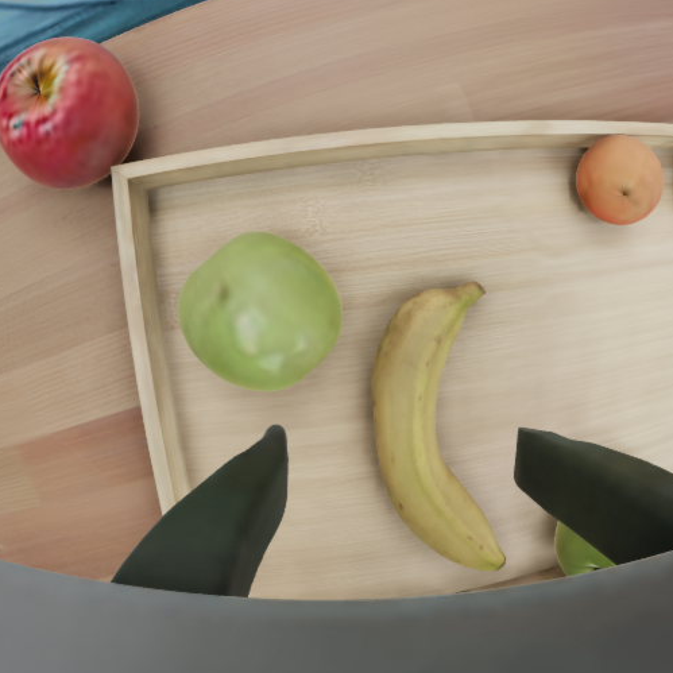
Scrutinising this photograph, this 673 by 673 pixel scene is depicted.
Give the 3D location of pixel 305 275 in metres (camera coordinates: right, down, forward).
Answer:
(-0.012, -0.025, 0.199)

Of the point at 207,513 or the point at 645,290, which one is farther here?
the point at 645,290

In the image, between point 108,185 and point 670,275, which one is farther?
point 670,275

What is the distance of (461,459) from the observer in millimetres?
281

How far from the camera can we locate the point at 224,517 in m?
0.089

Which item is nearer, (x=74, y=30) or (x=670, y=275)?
(x=670, y=275)

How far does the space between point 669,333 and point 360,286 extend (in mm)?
219

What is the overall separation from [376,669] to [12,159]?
0.806 feet

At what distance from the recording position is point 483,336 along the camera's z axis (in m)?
0.273

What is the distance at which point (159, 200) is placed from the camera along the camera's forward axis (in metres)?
0.249

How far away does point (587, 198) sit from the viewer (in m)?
0.251

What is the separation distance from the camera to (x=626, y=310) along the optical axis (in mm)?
281

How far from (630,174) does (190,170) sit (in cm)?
23.1

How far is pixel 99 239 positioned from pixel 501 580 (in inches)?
13.09

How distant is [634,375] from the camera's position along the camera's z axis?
0.940 ft

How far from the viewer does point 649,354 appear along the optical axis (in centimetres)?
28.6

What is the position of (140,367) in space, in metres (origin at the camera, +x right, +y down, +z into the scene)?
(-0.094, 0.016, 0.225)
